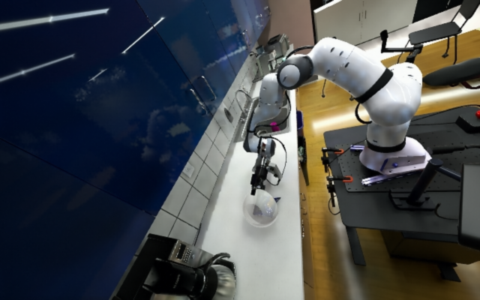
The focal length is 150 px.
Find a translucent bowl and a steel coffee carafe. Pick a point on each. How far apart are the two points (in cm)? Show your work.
Translucent bowl: at (261, 210), depth ≈ 70.8 cm
Steel coffee carafe: at (222, 290), depth ≈ 59.3 cm
Difference in the image plane ≈ 32.5 cm
Depth difference = 70.8 - 59.3 = 11.5 cm
Distance = √(difference in the image plane² + depth difference²) = √(32.5² + 11.5²) = 34.5 cm
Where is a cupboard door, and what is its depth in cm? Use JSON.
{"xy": [207, 52], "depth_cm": 68.4}
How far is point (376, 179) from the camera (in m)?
0.644
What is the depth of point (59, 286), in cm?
23.1
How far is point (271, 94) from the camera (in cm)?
61.1
